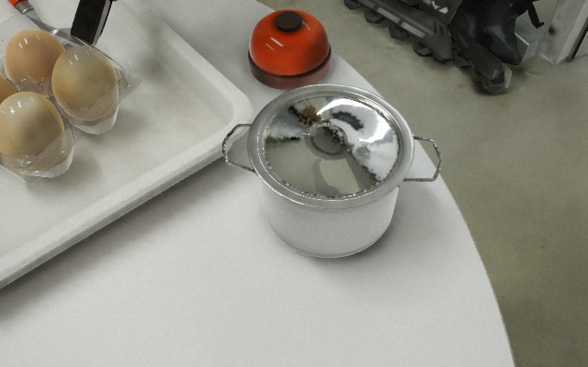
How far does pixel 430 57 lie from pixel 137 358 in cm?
136.4

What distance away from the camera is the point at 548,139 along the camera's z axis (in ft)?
4.414

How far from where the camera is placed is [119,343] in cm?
33.1

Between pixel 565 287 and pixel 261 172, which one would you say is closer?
pixel 261 172

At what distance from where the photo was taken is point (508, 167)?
1299mm

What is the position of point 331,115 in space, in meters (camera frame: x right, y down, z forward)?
(0.023, -0.043, 0.345)

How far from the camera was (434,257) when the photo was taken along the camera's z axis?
1.180ft

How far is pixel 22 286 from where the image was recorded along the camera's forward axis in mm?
355

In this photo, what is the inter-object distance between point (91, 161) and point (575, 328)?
39.54 inches

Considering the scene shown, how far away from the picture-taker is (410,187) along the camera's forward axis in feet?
1.289

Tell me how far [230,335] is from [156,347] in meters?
0.044

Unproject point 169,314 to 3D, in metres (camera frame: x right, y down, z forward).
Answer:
(-0.077, 0.081, 0.341)

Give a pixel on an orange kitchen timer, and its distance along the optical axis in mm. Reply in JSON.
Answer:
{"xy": [290, 59], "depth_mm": 432}

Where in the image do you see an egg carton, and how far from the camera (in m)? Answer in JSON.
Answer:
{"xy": [50, 61], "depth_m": 0.366}

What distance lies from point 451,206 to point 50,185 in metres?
0.283

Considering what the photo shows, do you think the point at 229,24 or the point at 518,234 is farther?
the point at 518,234

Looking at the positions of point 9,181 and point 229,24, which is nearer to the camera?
point 9,181

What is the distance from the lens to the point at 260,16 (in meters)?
0.511

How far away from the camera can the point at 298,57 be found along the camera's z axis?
0.432 metres
